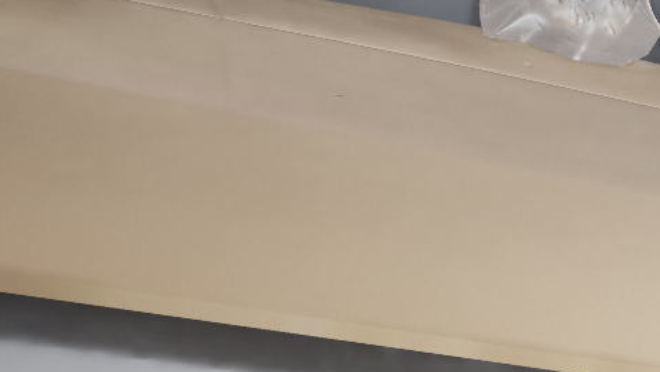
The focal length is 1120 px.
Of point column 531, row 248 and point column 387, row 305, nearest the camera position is point column 387, row 305.
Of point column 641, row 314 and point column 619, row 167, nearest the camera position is point column 641, row 314.
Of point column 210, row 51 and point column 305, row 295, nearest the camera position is point column 305, row 295.
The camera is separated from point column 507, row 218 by 491 mm.
